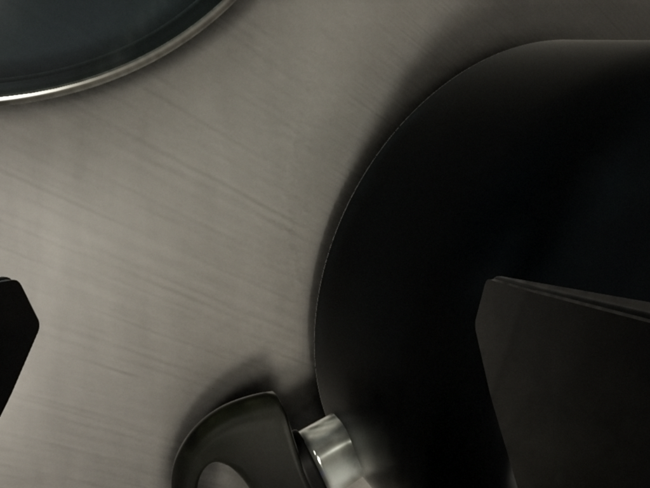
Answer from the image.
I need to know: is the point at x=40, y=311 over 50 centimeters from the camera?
No.

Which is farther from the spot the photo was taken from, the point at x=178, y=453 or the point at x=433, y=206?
The point at x=178, y=453 is deeper.

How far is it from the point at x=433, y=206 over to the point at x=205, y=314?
Roughly 10.1 centimeters in a straight line.

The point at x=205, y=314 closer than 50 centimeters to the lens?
Yes.

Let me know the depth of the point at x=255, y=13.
Estimated at 21.9 centimeters.

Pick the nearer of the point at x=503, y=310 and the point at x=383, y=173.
The point at x=503, y=310 is nearer the lens.

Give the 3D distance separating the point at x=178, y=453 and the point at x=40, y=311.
Approximately 7.8 centimeters.

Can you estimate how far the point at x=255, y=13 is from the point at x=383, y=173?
Close to 7.4 centimeters.

